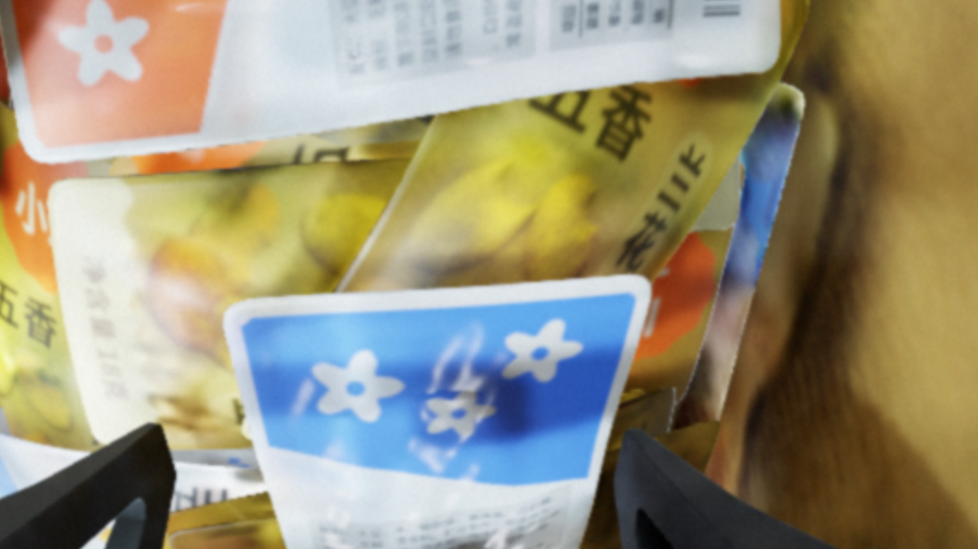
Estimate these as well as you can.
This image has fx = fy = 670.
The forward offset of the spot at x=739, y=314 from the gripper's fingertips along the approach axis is 0.027 m.
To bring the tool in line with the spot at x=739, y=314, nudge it right.
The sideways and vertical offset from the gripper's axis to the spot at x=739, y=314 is 0.074 m to the right and 0.013 m up.
